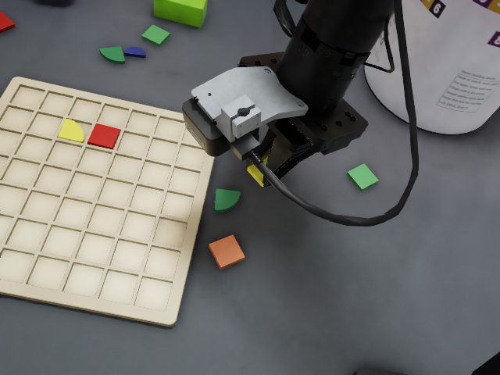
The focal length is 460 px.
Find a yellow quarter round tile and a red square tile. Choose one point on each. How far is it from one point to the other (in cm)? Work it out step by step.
Yellow quarter round tile: pixel (66, 133), depth ~ 45.9 cm
Red square tile: pixel (100, 135), depth ~ 46.5 cm
Offset in the image plane ~ 3.1 cm
Depth offset = 46.5 - 45.9 = 0.6 cm
Straight-line distance = sqrt(offset in the image plane**2 + depth offset**2) = sqrt(3.1**2 + 0.6**2) = 3.2 cm
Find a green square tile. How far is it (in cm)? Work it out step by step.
Pixel: (362, 180)
Opposite edges: (354, 168), (370, 186)
Apparent size = sqrt((370 - 354)**2 + (186 - 168)**2) = 24 px
Real size ~ 2.6 cm
Distance = focal length * real size / apparent size = 460 * 2.6 / 24 = 49.8 cm
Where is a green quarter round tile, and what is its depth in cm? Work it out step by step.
Pixel: (112, 55)
Opposite edges: (101, 55), (123, 55)
Apparent size = 123 - 101 = 22 px
Real size ~ 2.4 cm
Distance = focal length * real size / apparent size = 460 * 2.4 / 22 = 50.2 cm
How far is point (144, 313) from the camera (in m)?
0.38
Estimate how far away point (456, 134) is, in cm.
56.2
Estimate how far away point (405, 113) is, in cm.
55.2
